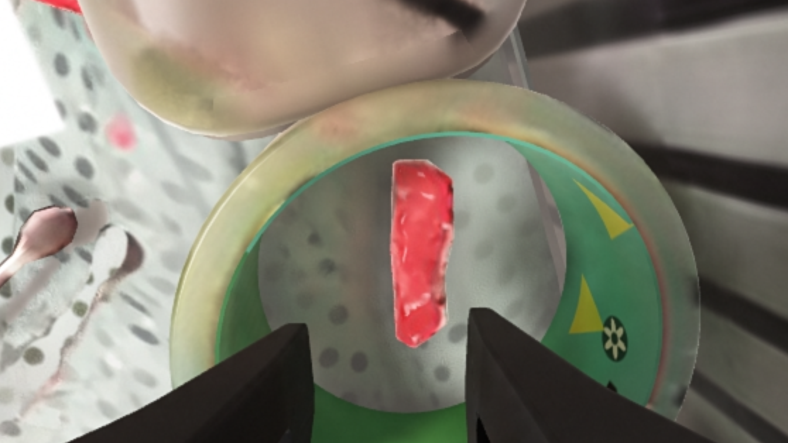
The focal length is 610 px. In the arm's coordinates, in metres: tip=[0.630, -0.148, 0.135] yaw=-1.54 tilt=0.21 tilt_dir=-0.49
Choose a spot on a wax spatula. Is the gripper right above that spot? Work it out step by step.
Wax spatula: pixel (51, 225)
Going straight down, the gripper lands at: (371, 239)
Offset right in the picture ≈ -0.068 m
Offset up in the picture ≈ 0.006 m
Picture right, in the arm's axes = (cos(yaw), sin(yaw)) = (cos(-1.54), sin(-1.54)) = (0.031, -1.000)
Picture up, in the arm's axes = (-sin(yaw), cos(yaw)) = (1.000, 0.031)
Move = offset right × picture right + offset up × picture up = -0.068 × (0.031, -1.000) + 0.006 × (1.000, 0.031) = (0.004, 0.068) m
Goal = tip + move = (0.630, -0.148) + (0.004, 0.068) = (0.634, -0.080) m
Distance to move = √(0.004² + 0.068²) = 0.068 m
Lined up (within 0.02 m)? 0.068 ≥ 0.02, so no
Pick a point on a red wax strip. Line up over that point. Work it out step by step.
Red wax strip: pixel (422, 285)
Going straight down, the gripper lands at: (371, 239)
Offset right in the picture ≈ 0.011 m
Offset up in the picture ≈ -0.010 m
Picture right, in the arm's axes = (cos(yaw), sin(yaw)) = (cos(-1.54), sin(-1.54)) = (0.031, -1.000)
Picture up, in the arm's axes = (-sin(yaw), cos(yaw)) = (1.000, 0.031)
Move = offset right × picture right + offset up × picture up = 0.011 × (0.031, -1.000) + (-0.010) × (1.000, 0.031) = (-0.010, -0.011) m
Goal = tip + move = (0.630, -0.148) + (-0.010, -0.011) = (0.620, -0.159) m
Distance to move = √((-0.010)² + (-0.011)²) = 0.015 m
Lined up already (within 0.02 m)? 0.015 < 0.02, so yes
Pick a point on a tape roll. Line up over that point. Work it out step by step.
Tape roll: pixel (613, 253)
Going straight down, the gripper lands at: (371, 239)
Offset right in the picture ≈ 0.045 m
Offset up in the picture ≈ 0.005 m (measured parallel to the ground, though from here the point appears below the landing spot)
Picture right, in the arm's axes = (cos(yaw), sin(yaw)) = (cos(-1.54), sin(-1.54)) = (0.031, -1.000)
Picture up, in the arm's axes = (-sin(yaw), cos(yaw)) = (1.000, 0.031)
Move = offset right × picture right + offset up × picture up = 0.045 × (0.031, -1.000) + 0.005 × (1.000, 0.031) = (0.006, -0.045) m
Goal = tip + move = (0.630, -0.148) + (0.006, -0.045) = (0.636, -0.193) m
Distance to move = √(0.006² + (-0.045)²) = 0.045 m
Lined up already (within 0.02 m)? 0.045 ≥ 0.02, so no
